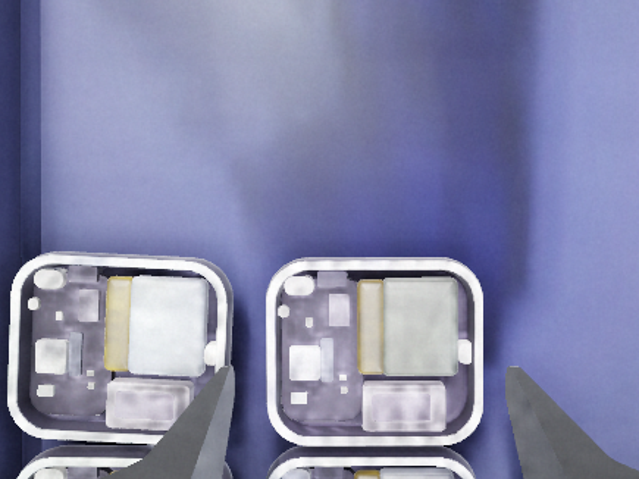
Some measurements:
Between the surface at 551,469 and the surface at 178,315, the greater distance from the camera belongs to the surface at 178,315.
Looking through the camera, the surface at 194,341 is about 0.14 m away.
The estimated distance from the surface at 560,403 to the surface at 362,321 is 0.05 m.
